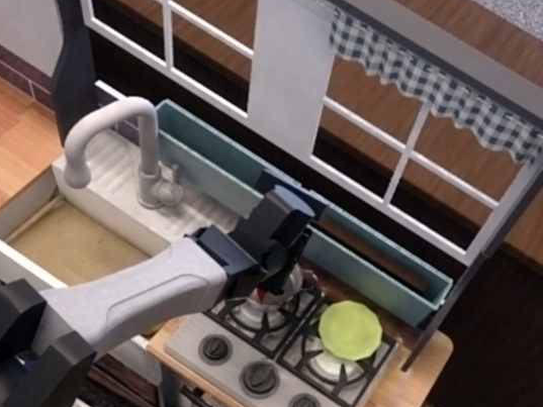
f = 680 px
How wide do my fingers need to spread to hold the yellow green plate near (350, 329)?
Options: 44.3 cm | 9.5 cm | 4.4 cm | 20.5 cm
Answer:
9.5 cm
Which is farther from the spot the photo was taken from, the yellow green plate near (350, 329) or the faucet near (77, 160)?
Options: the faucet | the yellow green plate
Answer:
the yellow green plate
